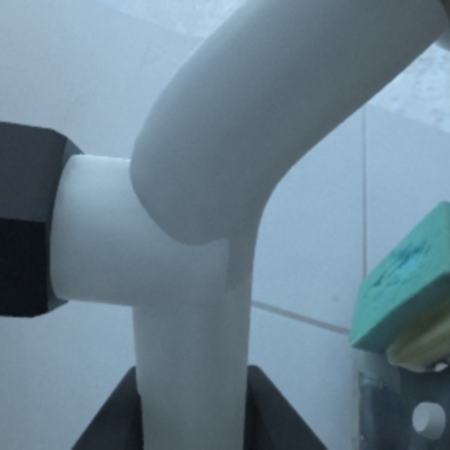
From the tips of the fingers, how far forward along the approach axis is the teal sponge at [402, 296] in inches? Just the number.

9.6

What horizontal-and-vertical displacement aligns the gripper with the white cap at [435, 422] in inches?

right by 7.0 / down by 9.0

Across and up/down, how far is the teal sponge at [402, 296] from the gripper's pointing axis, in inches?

right by 6.1 / down by 5.8

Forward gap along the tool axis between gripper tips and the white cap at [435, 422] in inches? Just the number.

7.9

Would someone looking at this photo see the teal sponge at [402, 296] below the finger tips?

no

